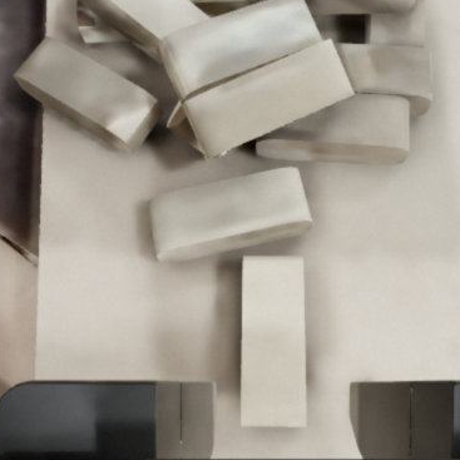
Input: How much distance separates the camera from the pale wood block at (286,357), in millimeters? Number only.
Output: 232
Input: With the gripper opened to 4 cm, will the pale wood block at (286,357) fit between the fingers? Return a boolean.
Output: True
